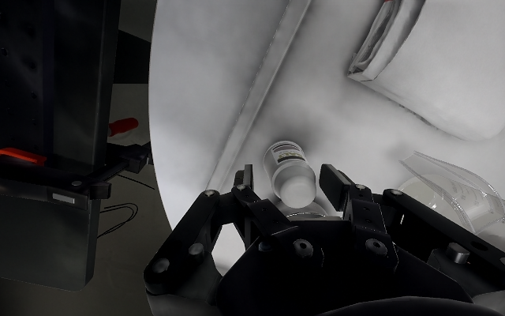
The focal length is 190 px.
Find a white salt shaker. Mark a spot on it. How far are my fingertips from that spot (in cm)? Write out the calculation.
Where the fingertips would meet: pixel (286, 172), depth ≈ 16.7 cm
White salt shaker: pixel (291, 174), depth ≈ 14.5 cm
Ahead = object depth - fingertip depth = 14.5 - 16.7 = -2.2 cm
Right of the fingertips ≈ 0.1 cm
Down from the fingertips ≈ 0.0 cm
Straight-line distance = √(ahead² + right² + down²) = √((-2.2)² + 0.1² + 0.0²) = 2.2 cm
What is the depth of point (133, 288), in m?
1.340
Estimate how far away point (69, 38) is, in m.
0.161
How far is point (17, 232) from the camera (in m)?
0.233
